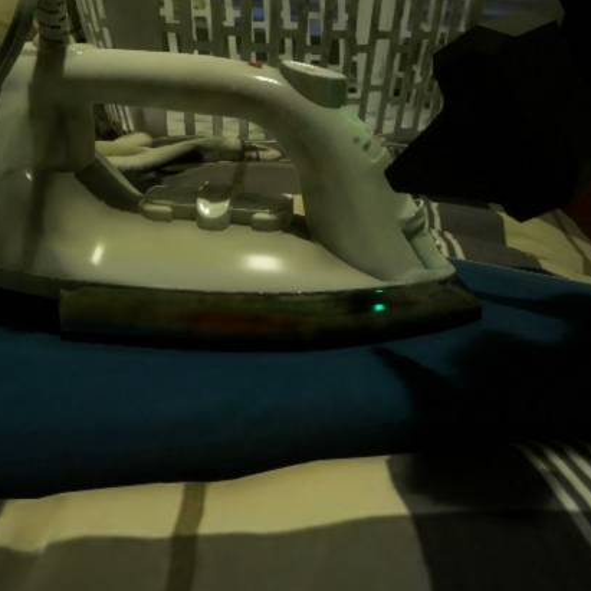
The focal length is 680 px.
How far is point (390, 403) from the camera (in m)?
0.295
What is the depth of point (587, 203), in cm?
191.0
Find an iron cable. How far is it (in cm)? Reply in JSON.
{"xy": [51, 23], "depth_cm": 30.3}
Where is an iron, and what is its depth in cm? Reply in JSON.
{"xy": [255, 281], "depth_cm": 31.7}
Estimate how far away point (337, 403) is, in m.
0.290
